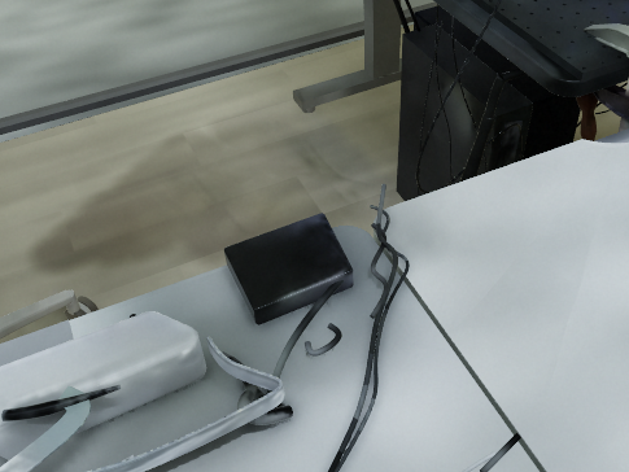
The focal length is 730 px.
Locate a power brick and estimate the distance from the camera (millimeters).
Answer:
[297,262], 778 millimeters

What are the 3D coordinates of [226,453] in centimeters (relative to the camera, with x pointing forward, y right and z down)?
(66.0, -7.9, 19.5)

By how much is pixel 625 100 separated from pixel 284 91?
1410 millimetres

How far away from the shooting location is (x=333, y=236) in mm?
802

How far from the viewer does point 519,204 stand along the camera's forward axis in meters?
0.865

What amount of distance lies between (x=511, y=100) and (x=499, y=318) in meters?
0.774

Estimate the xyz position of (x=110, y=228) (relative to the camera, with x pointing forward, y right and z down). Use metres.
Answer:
(1.896, -0.523, -0.018)

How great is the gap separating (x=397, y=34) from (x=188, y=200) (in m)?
0.782

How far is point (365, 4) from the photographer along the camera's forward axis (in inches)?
81.80

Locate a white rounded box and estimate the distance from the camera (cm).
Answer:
[142, 362], 65.9 cm

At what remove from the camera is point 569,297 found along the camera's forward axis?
0.765 meters

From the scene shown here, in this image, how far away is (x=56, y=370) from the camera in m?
0.656

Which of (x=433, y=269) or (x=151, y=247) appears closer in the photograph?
(x=433, y=269)

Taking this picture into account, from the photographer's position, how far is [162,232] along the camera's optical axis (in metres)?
1.878

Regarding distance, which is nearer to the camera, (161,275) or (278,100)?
(161,275)

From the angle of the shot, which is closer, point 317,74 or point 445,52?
point 445,52

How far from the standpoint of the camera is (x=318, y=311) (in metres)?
0.767

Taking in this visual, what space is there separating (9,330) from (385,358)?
105.9 cm

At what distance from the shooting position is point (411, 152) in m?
1.779
